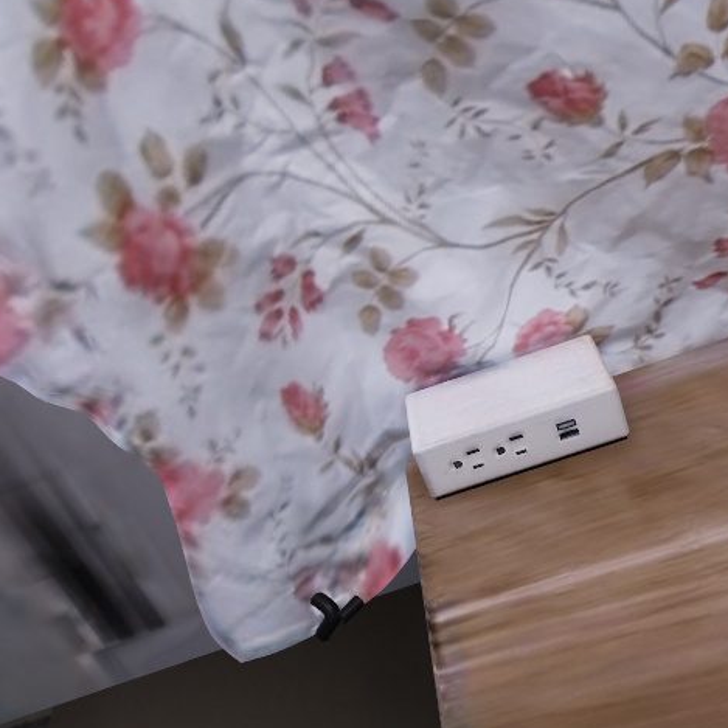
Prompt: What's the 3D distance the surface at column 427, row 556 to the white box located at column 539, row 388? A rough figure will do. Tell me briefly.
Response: Best guess: 0.13 meters.

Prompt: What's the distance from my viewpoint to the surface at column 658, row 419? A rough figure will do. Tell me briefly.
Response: Somewhere near 0.63 meters.

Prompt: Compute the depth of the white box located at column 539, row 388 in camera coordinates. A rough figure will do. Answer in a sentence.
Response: It's roughly 0.63 meters from the lens.

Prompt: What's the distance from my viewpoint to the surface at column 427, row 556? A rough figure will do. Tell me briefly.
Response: 0.61 meters from the camera.

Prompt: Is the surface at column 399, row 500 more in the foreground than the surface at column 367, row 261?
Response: nope

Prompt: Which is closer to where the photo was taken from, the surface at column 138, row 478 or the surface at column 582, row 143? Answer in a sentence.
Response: That would be the surface at column 582, row 143.

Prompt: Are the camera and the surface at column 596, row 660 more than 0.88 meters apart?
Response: nope

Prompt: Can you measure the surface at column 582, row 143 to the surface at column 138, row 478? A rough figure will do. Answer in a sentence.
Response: I'd say 1.24 meters.

